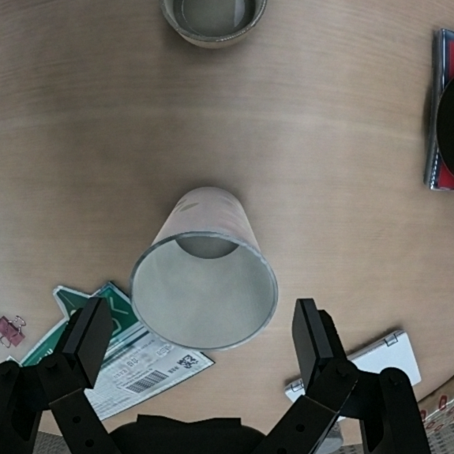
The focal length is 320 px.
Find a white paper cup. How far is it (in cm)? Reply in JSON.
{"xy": [180, 276], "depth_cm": 21.4}
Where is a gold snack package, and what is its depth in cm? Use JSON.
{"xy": [443, 398], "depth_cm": 34.3}
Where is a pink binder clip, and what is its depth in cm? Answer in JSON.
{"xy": [15, 339], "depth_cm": 29.3}
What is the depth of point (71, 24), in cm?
15.9
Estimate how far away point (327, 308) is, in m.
0.278
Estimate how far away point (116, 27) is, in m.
0.163
